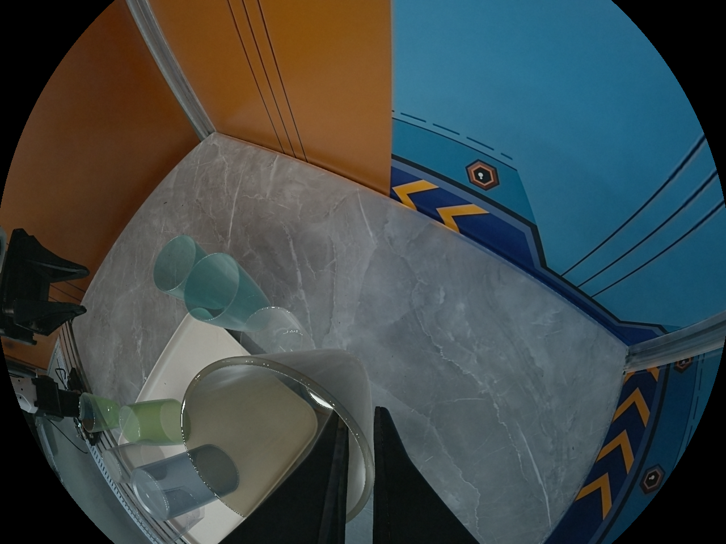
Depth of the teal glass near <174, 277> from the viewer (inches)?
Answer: about 11.6 inches
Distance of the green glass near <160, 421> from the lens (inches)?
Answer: about 8.6 inches
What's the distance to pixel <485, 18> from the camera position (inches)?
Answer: about 4.8 inches
